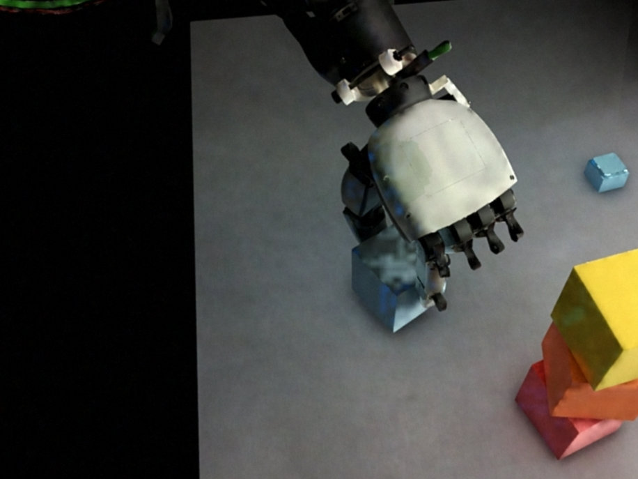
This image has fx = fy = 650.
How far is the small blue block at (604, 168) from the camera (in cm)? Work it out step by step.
Real size ≈ 3.6 cm
Edge pixels: (601, 155), (610, 189)
Size in the image = √((610 - 601)² + (189 - 155)²) = 35 px
Depth = focal length × real size / size in the image = 650 × 3.6 / 35 = 66.9 cm
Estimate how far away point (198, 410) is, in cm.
54.2
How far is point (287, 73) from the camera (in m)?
0.803
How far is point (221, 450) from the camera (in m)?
0.521
